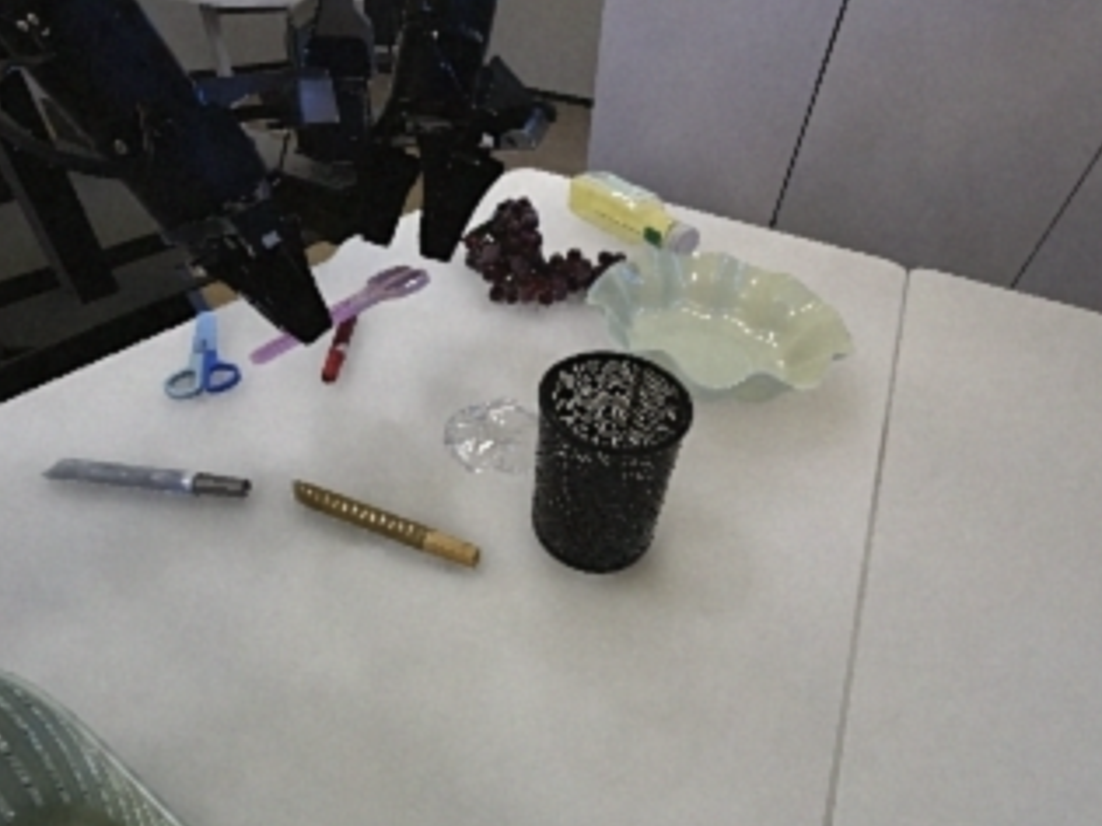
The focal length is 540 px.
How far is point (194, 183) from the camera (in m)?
0.264
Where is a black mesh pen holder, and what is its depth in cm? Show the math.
Pixel: (592, 516)
Edges: (605, 573), (618, 354)
Apparent span = sqrt((618 - 605)^2 + (573 - 354)^2) = 219 px
Actual span: about 12.9 cm
Distance = focal length * actual span / apparent span = 540 * 12.9 / 219 = 31.8 cm
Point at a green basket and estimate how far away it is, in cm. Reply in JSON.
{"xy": [99, 824], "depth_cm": 21.7}
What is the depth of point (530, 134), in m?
0.394
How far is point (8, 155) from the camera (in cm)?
50.8
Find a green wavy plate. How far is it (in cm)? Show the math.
Pixel: (760, 358)
Edges: (605, 321), (849, 335)
Apparent span = sqrt((849 - 605)^2 + (335 - 321)^2) = 244 px
Actual span: about 20.6 cm
Distance = focal length * actual span / apparent span = 540 * 20.6 / 244 = 45.6 cm
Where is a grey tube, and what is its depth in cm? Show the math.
Pixel: (162, 481)
Edges: (49, 467), (192, 482)
Apparent span = sqrt((192 - 49)^2 + (482 - 467)^2) = 144 px
Actual span: about 9.4 cm
Distance = focal length * actual span / apparent span = 540 * 9.4 / 144 = 35.2 cm
